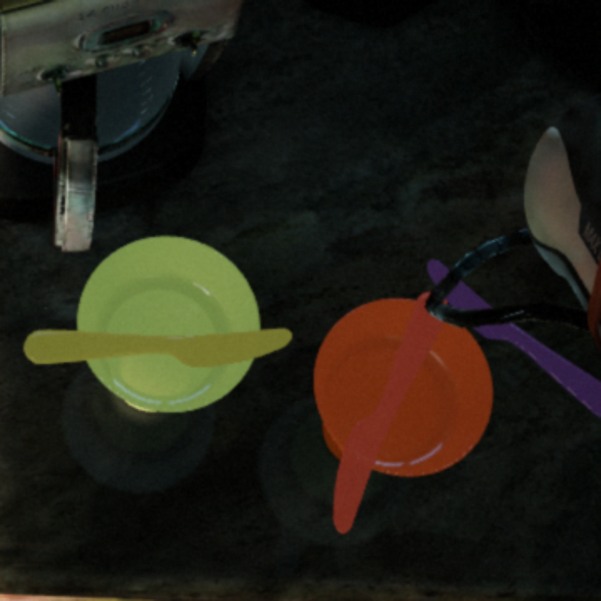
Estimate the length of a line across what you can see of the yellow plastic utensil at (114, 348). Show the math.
Physical span ≈ 16.8 cm
Edge pixels: (23, 349), (282, 347)
Span in pixels = √((282 − 23)² + (349 − 347)²) = 259 px
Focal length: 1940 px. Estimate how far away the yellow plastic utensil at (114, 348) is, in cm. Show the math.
Distance from the camera = focal length × physical span ÷ span in pixels = 1940 × 16.8 ÷ 259 = 125.8 cm
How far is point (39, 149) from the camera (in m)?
1.35
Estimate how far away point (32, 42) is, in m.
1.14
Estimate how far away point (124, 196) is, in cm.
142.3
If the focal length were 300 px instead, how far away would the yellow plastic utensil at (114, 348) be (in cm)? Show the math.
Distance from the camera = focal length × physical span ÷ span in pixels = 300 × 16.8 ÷ 259 = 19.5 cm
